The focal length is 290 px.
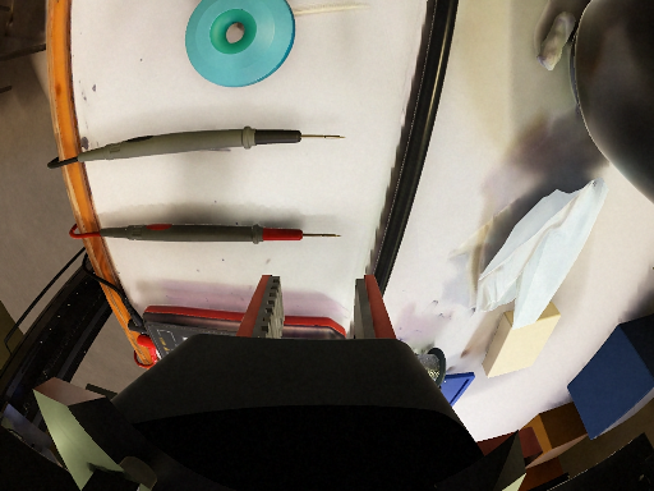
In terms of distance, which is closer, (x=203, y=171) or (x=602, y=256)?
(x=203, y=171)

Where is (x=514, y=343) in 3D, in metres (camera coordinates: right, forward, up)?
(0.144, 0.184, -0.075)

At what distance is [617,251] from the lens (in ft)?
0.518

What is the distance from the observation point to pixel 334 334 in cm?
17.5

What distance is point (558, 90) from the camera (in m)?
0.103

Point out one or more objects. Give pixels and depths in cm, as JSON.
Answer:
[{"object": "white tissue paper", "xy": [543, 230], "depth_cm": 12.4}, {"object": "red-accented multimeter probe", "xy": [146, 233], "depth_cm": 14.2}, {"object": "teal desoldering braid spool", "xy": [257, 38], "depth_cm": 9.3}, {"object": "long black rod", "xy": [433, 74], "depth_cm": 9.8}, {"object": "grey-green multimeter probe", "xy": [174, 141], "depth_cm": 11.5}]

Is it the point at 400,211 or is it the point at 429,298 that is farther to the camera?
the point at 429,298

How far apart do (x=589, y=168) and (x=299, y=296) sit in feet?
0.666

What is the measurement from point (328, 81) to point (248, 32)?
0.132ft

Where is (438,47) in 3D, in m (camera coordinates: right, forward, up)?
(0.045, 0.092, 0.079)

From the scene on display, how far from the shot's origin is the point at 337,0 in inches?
3.59

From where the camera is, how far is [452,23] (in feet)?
0.282

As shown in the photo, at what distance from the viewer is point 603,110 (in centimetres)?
7.1

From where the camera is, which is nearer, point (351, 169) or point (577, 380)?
point (351, 169)

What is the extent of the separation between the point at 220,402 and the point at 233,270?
0.160 meters

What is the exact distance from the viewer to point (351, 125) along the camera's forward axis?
12.2 cm

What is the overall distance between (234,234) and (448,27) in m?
0.138

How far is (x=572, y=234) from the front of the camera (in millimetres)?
122
